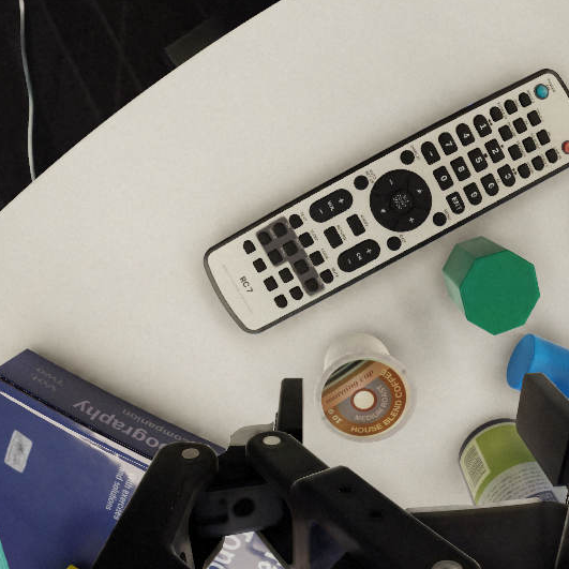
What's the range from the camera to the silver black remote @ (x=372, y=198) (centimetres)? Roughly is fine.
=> About 24 centimetres from the camera.
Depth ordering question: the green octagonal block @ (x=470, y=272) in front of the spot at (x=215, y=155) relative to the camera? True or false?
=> true
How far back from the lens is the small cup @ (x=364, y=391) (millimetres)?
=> That's 235 millimetres.
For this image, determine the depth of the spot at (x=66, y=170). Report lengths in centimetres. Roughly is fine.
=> Its depth is about 27 centimetres.
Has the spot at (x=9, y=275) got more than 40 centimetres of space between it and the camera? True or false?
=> false
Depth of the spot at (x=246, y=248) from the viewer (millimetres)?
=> Close to 250 millimetres.
